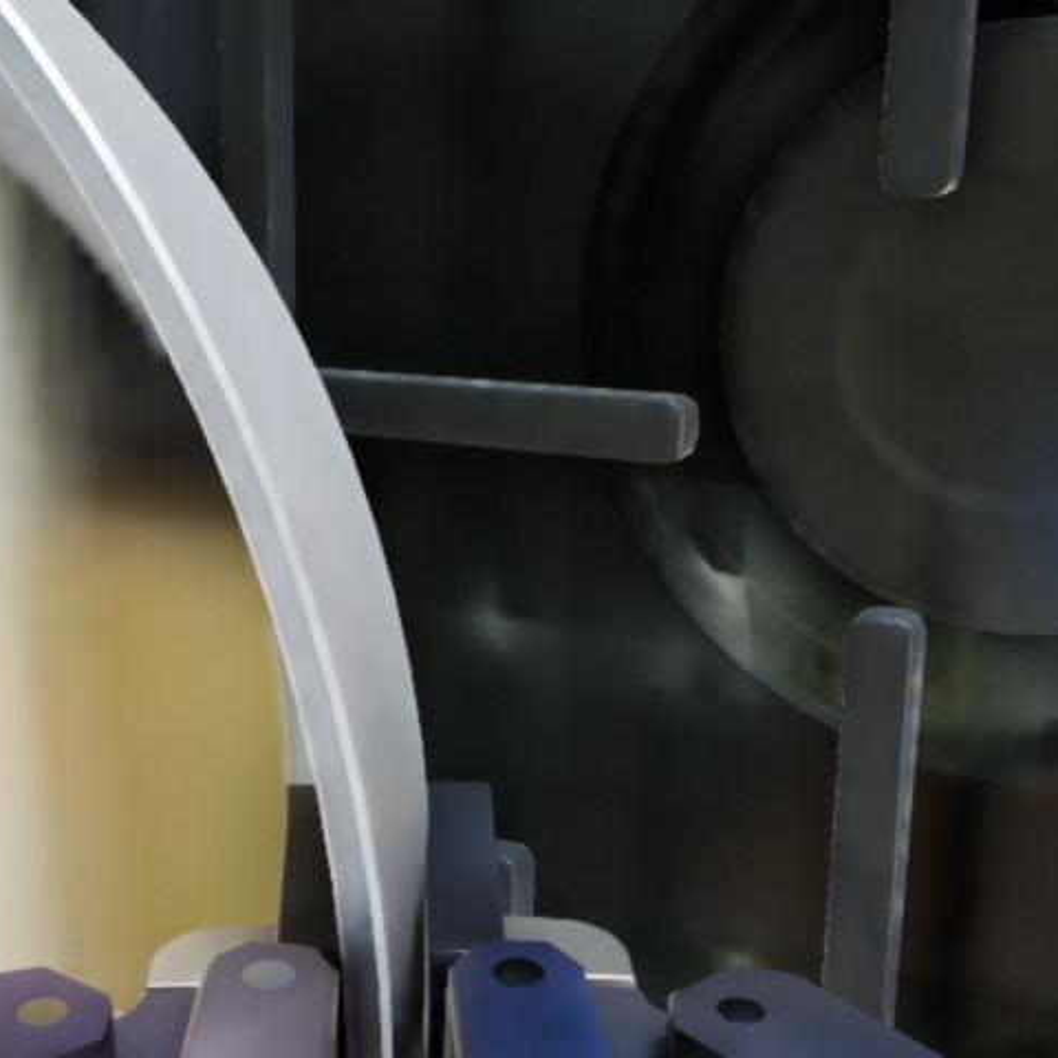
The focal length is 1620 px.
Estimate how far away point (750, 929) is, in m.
0.291
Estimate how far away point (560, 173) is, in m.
0.279
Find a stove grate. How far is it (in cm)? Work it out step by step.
Location: (867, 801)
Endpoints: (835, 812), (910, 818)
Apparent size = √((910 - 835)² + (818 - 812)²) = 75 px
Real size ≈ 1.0 cm
Distance = focal length × real size / apparent size = 1620 × 1.0 / 75 = 21.6 cm
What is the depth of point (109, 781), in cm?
22.3
